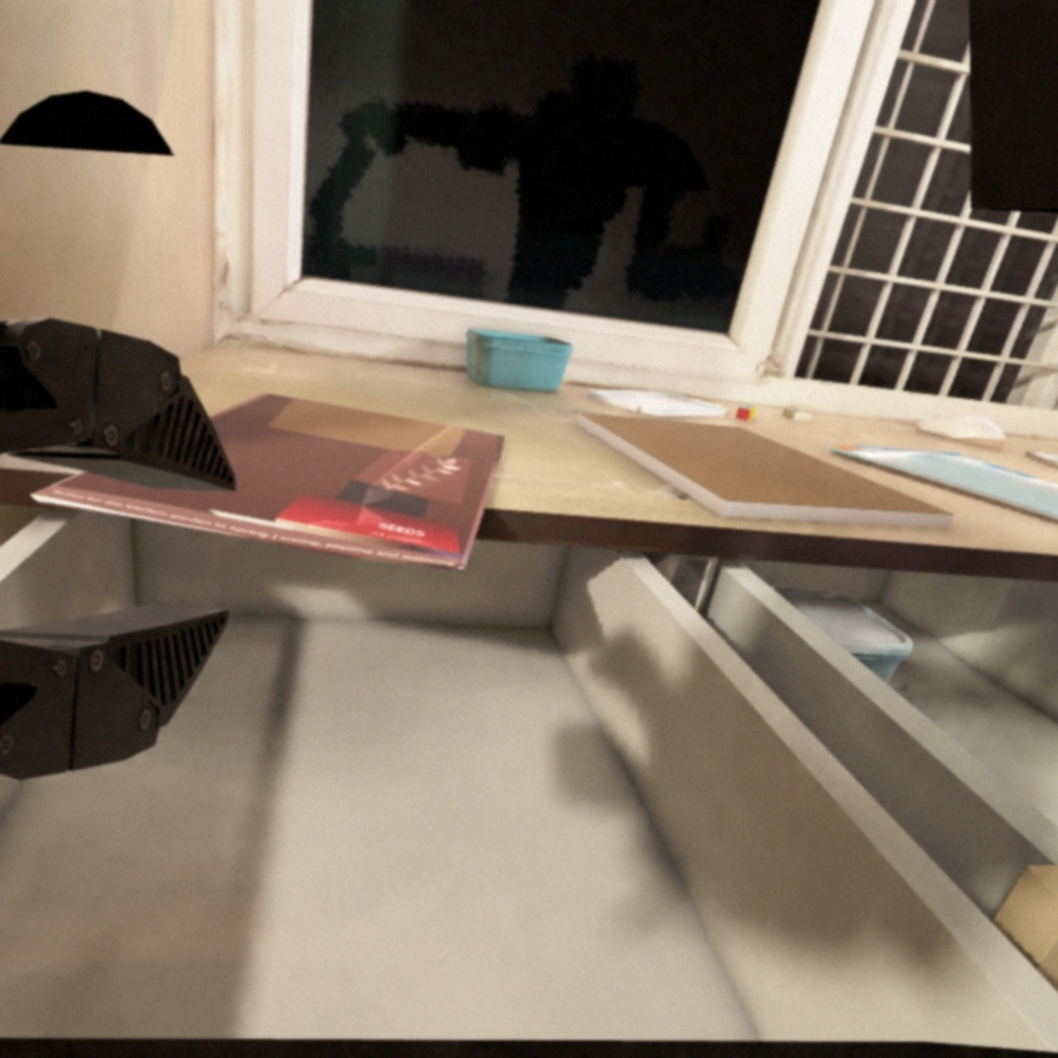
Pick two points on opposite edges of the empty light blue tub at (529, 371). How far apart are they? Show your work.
Real span ≈ 13.2 cm
Opposite edges: (467, 356), (566, 367)
Span in the image = √((566 − 467)² + (367 − 356)²) = 100 px
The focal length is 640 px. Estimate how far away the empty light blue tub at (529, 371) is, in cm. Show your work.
Depth = focal length × real span / span in the image = 640 × 13.2 / 100 = 84.5 cm
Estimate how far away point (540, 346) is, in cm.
82.2
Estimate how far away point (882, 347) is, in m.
1.302
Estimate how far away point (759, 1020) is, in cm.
27.0
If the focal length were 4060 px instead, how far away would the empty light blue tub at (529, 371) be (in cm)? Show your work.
Depth = focal length × real span / span in the image = 4060 × 13.2 / 100 = 535.9 cm
